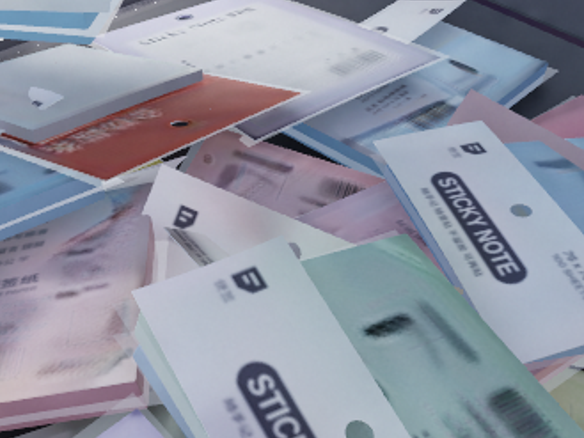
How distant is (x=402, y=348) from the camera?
16.7cm

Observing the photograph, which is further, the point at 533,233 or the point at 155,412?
the point at 533,233

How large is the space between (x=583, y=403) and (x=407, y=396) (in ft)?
0.210

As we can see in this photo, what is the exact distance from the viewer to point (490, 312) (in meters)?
0.188

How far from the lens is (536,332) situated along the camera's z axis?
0.599ft

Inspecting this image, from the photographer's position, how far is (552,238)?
0.668 feet

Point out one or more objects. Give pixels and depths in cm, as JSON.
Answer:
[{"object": "blue sticky note pack", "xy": [536, 247], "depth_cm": 20.2}, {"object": "red note pack", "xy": [144, 105], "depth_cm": 26.1}]

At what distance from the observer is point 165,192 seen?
0.210 meters

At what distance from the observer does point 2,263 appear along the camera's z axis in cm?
20.4

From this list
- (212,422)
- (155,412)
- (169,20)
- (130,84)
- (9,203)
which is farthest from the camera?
(169,20)

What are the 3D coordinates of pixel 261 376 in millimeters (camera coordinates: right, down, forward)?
(-6, 30, 146)

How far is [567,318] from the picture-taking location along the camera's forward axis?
0.605 feet

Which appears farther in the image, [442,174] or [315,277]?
[442,174]

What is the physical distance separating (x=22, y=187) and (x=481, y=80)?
0.186 metres

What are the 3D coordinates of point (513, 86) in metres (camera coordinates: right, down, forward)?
(0.086, -0.052, 0.310)

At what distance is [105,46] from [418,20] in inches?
5.27

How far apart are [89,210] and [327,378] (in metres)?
0.100

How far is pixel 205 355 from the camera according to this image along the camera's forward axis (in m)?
0.146
